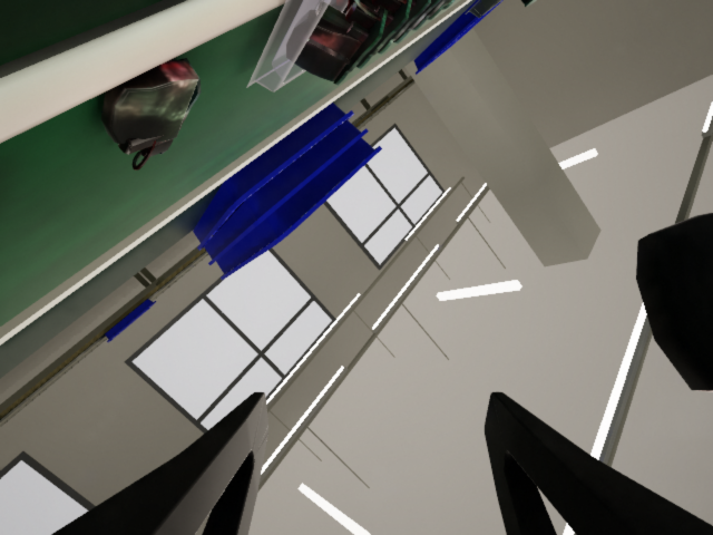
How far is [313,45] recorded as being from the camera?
0.279 meters

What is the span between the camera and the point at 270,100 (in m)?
0.462

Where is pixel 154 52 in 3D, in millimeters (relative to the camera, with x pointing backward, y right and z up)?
(-185, -95, 100)

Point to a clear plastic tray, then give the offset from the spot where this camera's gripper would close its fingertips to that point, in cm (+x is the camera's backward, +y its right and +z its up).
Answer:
(285,41), offset (-15.6, -5.3, 19.1)

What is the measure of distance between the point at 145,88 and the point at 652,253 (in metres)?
0.223

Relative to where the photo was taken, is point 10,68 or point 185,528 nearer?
point 185,528

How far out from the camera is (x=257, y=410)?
0.101 m

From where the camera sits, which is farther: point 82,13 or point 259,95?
point 259,95

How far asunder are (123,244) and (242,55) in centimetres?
35.3

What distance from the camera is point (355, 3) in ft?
0.821

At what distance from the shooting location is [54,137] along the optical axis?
20.2cm

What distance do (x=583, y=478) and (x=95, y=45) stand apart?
20.2cm

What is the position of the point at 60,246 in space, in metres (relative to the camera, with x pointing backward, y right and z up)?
(-0.361, -0.269, 0.019)

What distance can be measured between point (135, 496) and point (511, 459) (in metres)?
0.079

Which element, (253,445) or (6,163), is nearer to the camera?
(253,445)

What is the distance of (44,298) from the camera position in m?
0.475

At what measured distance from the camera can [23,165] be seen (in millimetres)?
204

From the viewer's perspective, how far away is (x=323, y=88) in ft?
2.137
